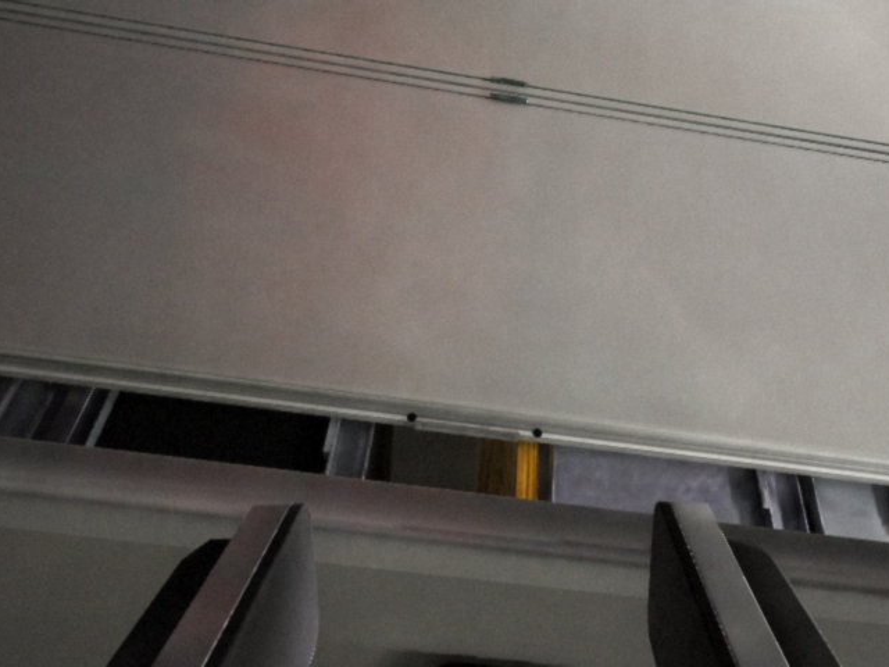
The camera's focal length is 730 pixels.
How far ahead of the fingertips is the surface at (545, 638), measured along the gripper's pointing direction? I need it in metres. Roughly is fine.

about 0.04m

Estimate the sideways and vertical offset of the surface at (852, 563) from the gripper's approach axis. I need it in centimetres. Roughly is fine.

right: 7cm; down: 3cm

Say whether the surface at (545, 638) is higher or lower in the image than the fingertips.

lower

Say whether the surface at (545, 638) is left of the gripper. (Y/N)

N

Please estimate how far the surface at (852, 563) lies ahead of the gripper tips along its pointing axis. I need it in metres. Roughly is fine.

about 0.04m

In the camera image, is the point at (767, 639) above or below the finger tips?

below

